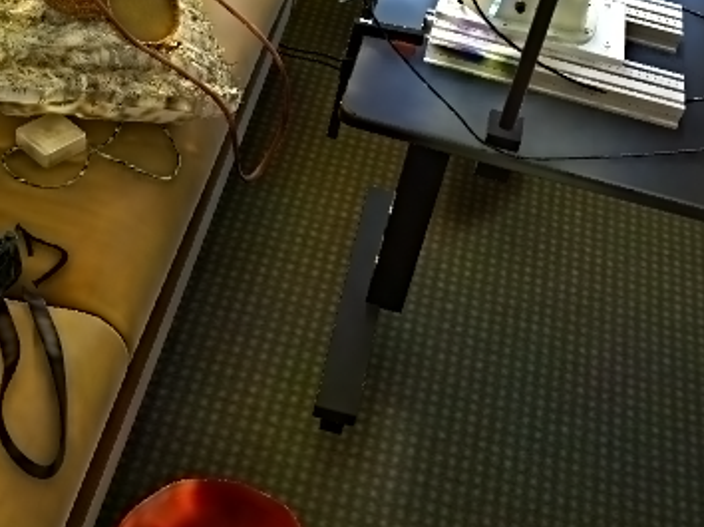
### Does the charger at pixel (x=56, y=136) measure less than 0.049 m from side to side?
no

